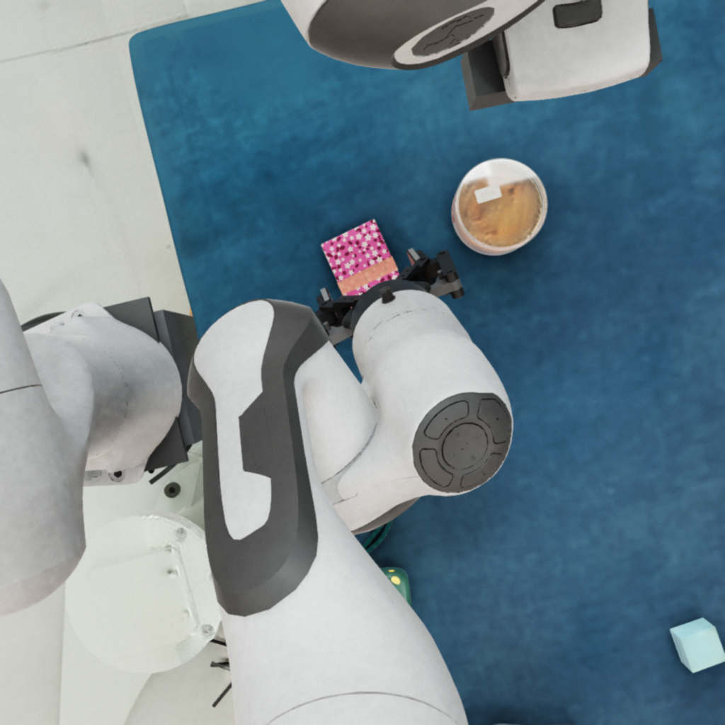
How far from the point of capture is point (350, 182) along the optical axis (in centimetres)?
87.3

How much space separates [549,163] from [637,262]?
0.133m

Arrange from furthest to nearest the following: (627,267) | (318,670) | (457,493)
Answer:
(627,267), (457,493), (318,670)

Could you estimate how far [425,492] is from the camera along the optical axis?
56.2cm

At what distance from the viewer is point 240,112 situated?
87.3 centimetres

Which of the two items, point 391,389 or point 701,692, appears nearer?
point 391,389

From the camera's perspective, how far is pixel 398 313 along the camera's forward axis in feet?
2.118

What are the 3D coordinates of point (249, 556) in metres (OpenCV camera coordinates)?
(-0.054, 0.094, 0.418)

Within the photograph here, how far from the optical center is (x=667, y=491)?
873 millimetres

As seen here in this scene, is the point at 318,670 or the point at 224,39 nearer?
the point at 318,670

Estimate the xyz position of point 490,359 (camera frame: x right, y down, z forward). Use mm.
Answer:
(129, -3, 874)

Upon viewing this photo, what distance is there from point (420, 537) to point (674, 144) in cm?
47.2

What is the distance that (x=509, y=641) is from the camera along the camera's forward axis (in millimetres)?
876

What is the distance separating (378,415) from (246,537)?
0.618ft

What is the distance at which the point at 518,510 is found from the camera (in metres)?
0.875

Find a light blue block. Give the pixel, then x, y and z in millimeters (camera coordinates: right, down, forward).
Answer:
(702, 653), at (331, 283, 843)

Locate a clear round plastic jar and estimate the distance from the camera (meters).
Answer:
(508, 212), 0.823 meters

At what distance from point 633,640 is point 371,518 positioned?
0.422 m

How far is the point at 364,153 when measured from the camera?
34.37 inches
